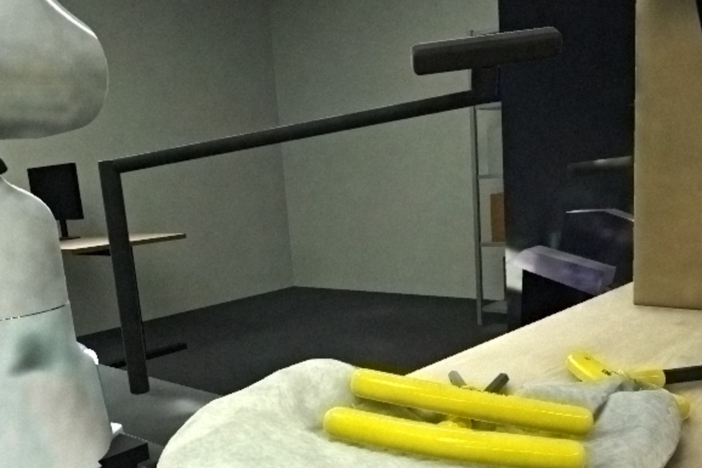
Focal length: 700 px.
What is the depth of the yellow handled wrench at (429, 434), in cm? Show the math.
Physical size ≈ 12.9 cm
Edge pixels: (324, 420), (585, 457)
Apparent size = sqrt((585 - 324)^2 + (457 - 420)^2) = 264 px
Distance from the camera = focal length * physical size / apparent size = 700 * 12.9 / 264 = 34.2 cm
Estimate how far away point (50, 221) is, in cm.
56.7
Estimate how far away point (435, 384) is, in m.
0.372
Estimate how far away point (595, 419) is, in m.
0.388
